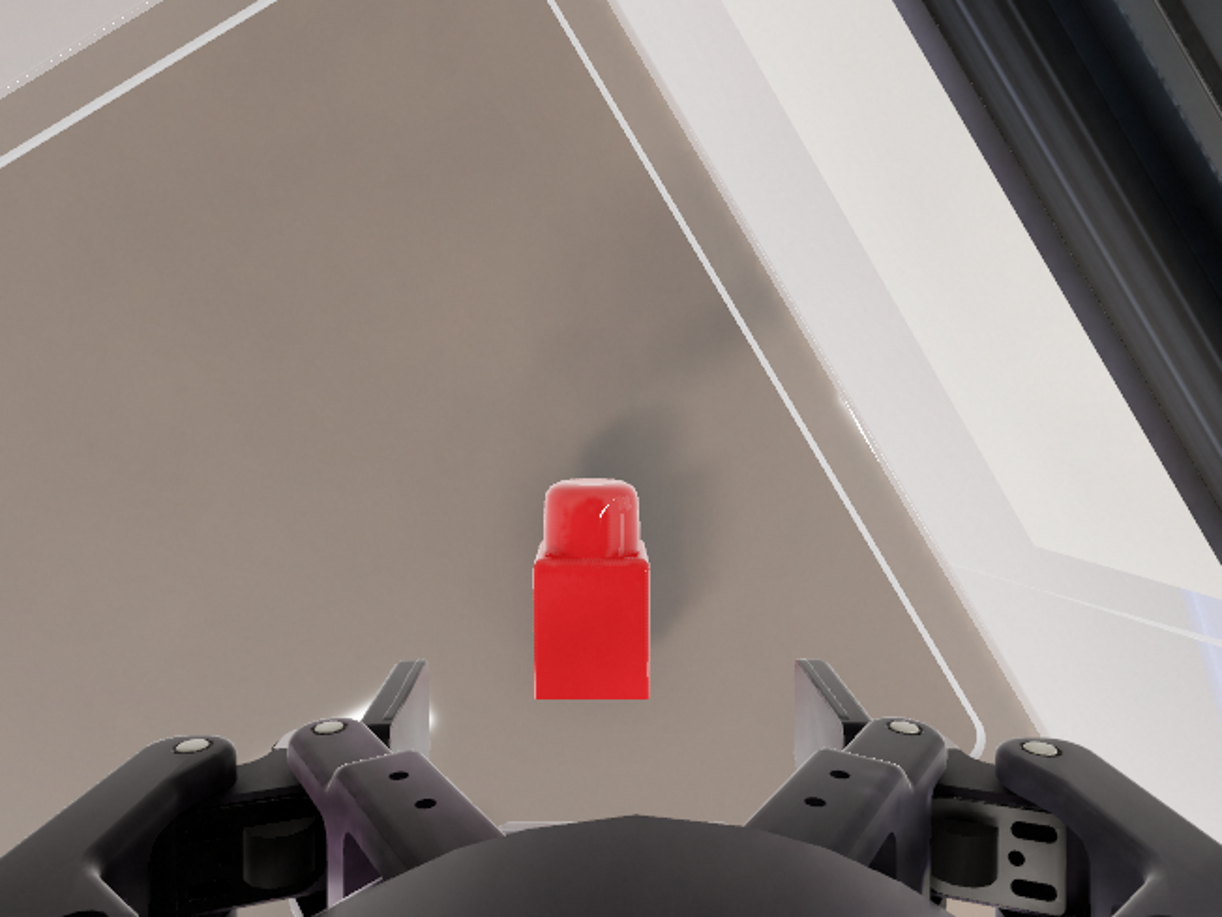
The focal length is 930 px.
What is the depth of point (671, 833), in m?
0.061
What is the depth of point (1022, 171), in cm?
11.8
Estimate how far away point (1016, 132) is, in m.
0.117
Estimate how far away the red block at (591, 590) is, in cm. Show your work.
Physical size ≈ 5.9 cm
Edges: (591, 478), (591, 699)
Size in the image = 699 - 478 = 221 px
Depth = focal length * physical size / size in the image = 930 * 5.9 / 221 = 24.8 cm
